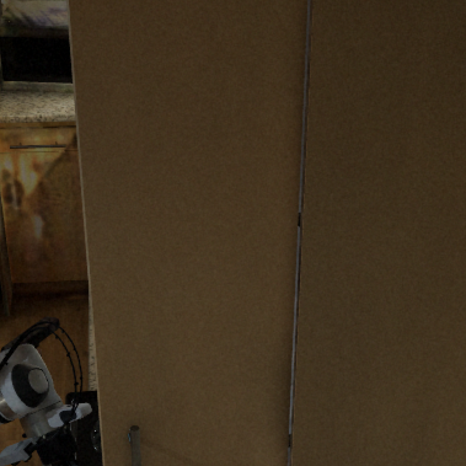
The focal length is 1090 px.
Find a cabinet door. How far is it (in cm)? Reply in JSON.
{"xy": [201, 76], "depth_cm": 118.5}
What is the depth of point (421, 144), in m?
1.291
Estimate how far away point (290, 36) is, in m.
1.196
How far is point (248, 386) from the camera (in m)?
1.444
